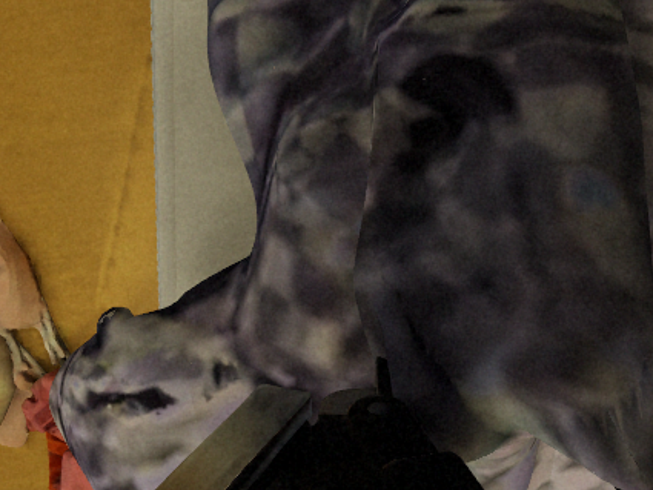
How do the surface at [265, 146] and the surface at [94, 82] compare, which is closer to the camera? Reply in plain English.
Pretty sure it's the surface at [265, 146].
Does the gap between the lens and the surface at [334, 13] exceed 70 mm? (Y/N)
Y
Range to the surface at [286, 132] (millimetres)? Reply in plain English.
That's 142 mm.
Which is closer to where the photo was taken from, the surface at [324, 154] or the surface at [335, 357]? Reply in plain English.
Should be the surface at [324, 154].
The surface at [343, 226] is how far from the camera (millimetres)? Reply in plain English.
The surface at [343, 226] sits about 144 mm away.
What is the distance between the surface at [94, 82] and the surface at [334, 13], measured point to point (millimetres)? Reply in plain English.
Approximately 352 mm.
